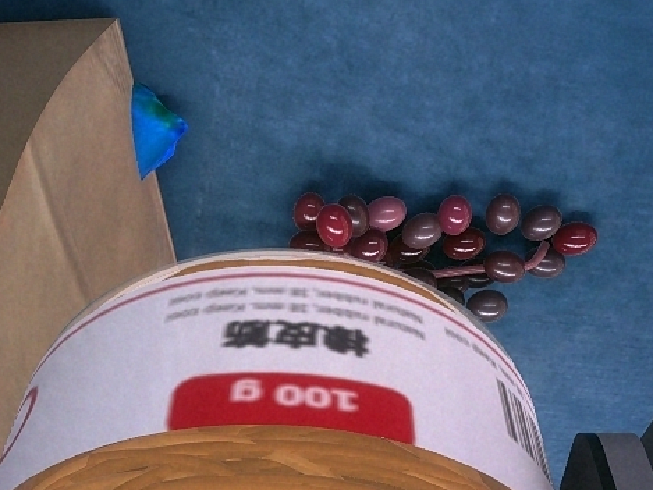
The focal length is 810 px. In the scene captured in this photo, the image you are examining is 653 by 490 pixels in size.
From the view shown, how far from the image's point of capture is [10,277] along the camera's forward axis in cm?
24.2

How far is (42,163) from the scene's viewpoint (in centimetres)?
27.7

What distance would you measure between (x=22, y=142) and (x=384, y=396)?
8.15 inches

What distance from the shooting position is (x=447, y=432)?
9.4cm

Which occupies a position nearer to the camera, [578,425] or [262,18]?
[262,18]

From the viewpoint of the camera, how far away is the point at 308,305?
103 mm

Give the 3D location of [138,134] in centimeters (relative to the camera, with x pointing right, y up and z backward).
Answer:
(-8.5, 5.0, -36.4)

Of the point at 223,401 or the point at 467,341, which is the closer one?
the point at 223,401

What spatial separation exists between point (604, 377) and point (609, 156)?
0.530 ft

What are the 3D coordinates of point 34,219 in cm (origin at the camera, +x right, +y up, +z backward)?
(-9.6, 0.8, -26.6)

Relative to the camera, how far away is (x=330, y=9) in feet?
1.141

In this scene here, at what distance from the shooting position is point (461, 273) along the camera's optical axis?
0.415m

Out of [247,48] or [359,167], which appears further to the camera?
[359,167]

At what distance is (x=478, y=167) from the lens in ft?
1.304

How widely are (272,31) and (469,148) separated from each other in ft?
0.362

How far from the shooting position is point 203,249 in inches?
16.97

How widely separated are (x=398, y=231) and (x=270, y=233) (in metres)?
0.067
